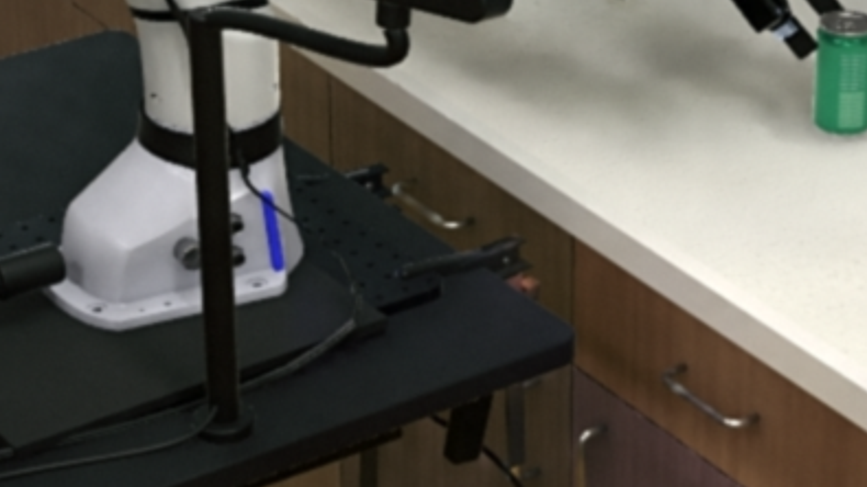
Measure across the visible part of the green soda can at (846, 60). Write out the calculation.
Real size ≈ 11.5 cm
Endpoints: (842, 135), (849, 11)
Size in the image = √((849 - 842)² + (135 - 11)²) = 124 px
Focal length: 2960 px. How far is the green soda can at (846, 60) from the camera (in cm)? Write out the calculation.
Distance from the camera = focal length · real size / size in the image = 2960 · 11.5 / 124 = 274.5 cm
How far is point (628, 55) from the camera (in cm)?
288.7
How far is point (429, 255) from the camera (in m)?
2.518
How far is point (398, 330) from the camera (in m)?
2.401
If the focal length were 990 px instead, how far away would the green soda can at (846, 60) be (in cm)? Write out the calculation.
Distance from the camera = focal length · real size / size in the image = 990 · 11.5 / 124 = 91.8 cm
